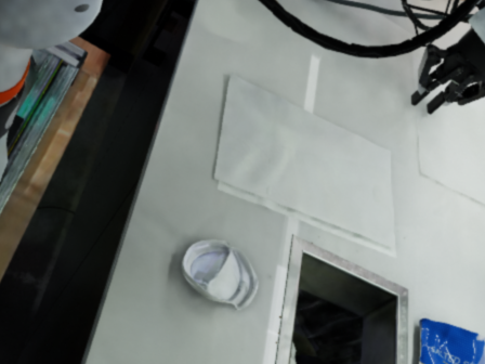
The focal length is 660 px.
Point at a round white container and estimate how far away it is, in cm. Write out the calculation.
Pixel: (225, 271)
Edges: (185, 254), (256, 289)
Size in pixels = √((256 - 185)² + (289 - 254)²) = 79 px
Physical size ≈ 9.2 cm
Depth = focal length × physical size / size in pixels = 660 × 9.2 / 79 = 76.9 cm
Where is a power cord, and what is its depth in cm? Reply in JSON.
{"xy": [391, 11], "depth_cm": 114.1}
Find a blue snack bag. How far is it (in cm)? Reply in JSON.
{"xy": [454, 355], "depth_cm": 86.0}
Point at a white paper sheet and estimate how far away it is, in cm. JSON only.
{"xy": [338, 187], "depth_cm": 92.7}
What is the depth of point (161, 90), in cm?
103.2
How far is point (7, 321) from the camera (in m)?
1.498
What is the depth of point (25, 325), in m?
1.514
